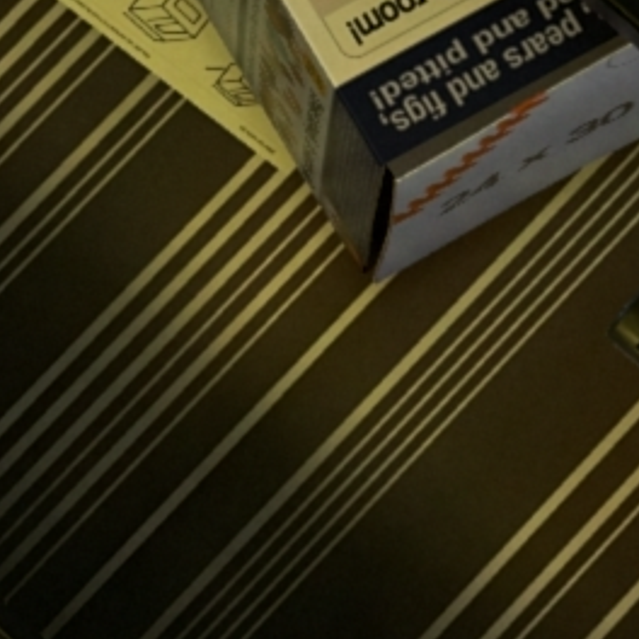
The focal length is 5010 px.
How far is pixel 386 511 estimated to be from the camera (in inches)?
62.36

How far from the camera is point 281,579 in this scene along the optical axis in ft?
5.176

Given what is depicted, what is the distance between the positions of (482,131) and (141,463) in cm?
18.1

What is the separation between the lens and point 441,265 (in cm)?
160.4

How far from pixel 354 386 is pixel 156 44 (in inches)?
5.09

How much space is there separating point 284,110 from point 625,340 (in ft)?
1.322

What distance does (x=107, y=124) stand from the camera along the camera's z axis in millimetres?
1612

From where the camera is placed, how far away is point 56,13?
1620mm

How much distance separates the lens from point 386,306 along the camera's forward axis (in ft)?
5.249

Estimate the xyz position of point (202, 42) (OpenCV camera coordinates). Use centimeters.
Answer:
(-3.8, -9.0, 161.7)

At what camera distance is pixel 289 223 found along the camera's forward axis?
160.6cm

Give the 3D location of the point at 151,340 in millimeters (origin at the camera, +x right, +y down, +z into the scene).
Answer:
(-54, 7, 1595)

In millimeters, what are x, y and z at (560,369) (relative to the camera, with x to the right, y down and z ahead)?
(77, 16, 1596)

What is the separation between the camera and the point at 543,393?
62.77 inches

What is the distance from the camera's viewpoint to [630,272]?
160.5 centimetres
